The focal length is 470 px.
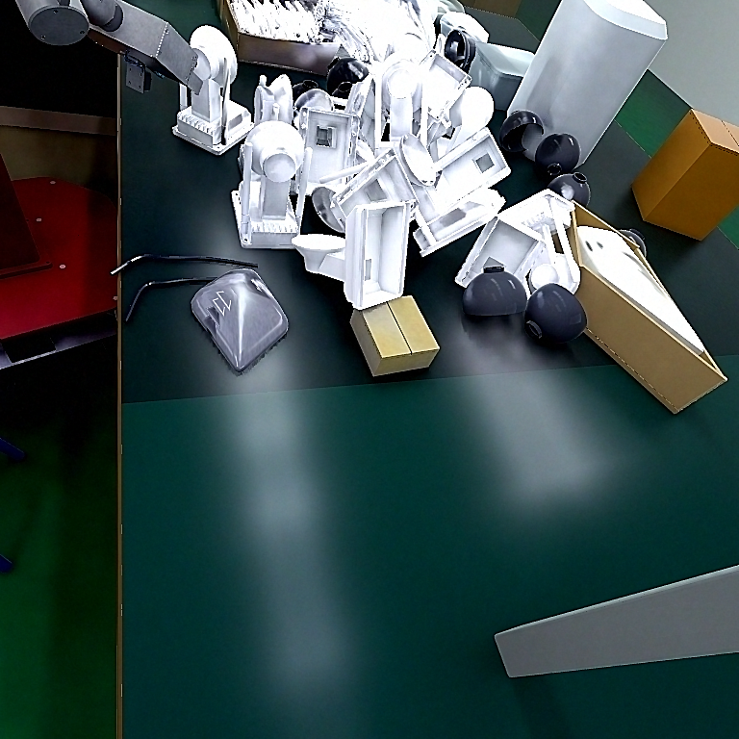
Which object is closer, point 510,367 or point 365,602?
point 365,602

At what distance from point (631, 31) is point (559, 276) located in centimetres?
58.4

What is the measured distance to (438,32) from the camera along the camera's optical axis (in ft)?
4.98

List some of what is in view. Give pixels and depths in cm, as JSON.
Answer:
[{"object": "black housing", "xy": [554, 151], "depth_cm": 106.4}, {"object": "brown cardboard box", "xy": [312, 62], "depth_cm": 110.3}, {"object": "white plastic fixture", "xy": [392, 179], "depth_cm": 72.1}]

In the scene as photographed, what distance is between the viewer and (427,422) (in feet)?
2.08

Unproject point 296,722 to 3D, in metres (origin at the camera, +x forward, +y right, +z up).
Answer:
(0.415, -0.064, -0.310)

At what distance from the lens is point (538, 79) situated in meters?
1.11

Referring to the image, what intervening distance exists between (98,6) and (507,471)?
73.7cm

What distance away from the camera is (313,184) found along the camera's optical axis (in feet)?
2.72

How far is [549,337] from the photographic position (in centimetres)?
74.2

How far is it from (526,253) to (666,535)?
0.46 meters

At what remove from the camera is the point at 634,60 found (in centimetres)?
97.9

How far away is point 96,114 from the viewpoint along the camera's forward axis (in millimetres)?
1220

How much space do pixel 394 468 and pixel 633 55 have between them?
3.287 ft

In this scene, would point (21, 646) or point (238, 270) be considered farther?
point (21, 646)

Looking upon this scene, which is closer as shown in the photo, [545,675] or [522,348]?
[545,675]

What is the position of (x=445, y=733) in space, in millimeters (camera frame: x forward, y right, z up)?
(439, 71, -339)

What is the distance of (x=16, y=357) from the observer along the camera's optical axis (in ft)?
3.48
